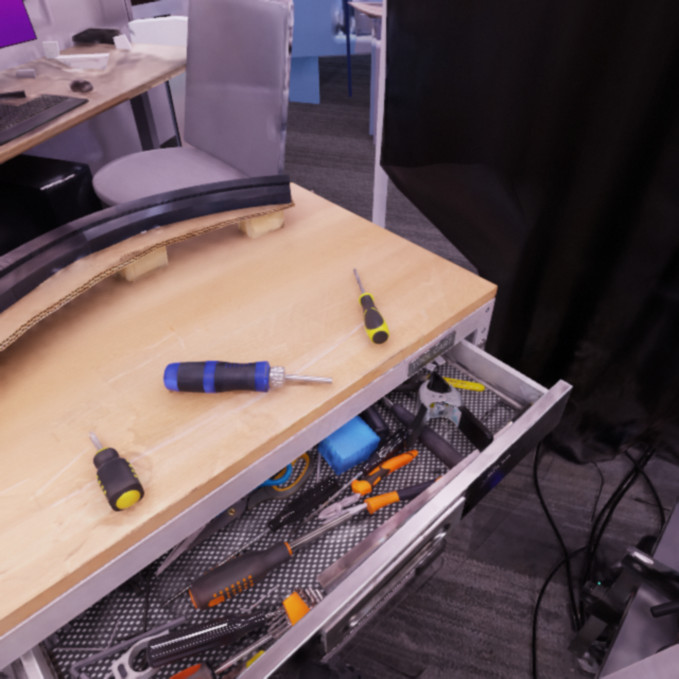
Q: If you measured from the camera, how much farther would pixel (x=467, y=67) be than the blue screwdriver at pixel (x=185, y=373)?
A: approx. 47 centimeters
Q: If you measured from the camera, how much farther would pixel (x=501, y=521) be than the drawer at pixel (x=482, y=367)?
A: approx. 68 centimeters
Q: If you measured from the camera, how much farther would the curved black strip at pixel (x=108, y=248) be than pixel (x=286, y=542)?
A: approx. 16 centimeters
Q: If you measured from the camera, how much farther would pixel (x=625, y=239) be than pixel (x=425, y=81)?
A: approx. 18 centimeters
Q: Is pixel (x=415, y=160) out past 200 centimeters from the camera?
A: no
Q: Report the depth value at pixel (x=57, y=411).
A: approx. 58 centimeters
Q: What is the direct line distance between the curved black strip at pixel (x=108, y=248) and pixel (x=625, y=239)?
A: approx. 109 centimeters
